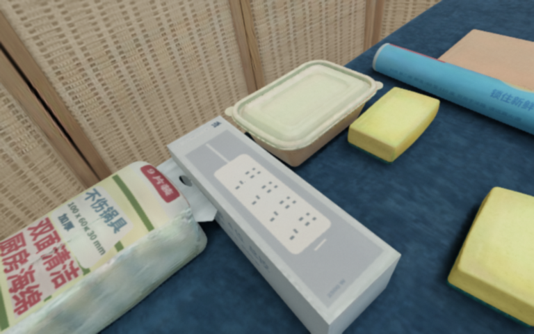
(1) Find which of the white long box at (x=283, y=210) and the blue cylinder at (x=413, y=67) lies farther from the camera. Answer in JSON.
Solution: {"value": "blue cylinder"}
(2) What's your best estimate of how long the yellow sponge at (x=398, y=128) is in centimeters? Answer in JSON.
Solution: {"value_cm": 11.1}
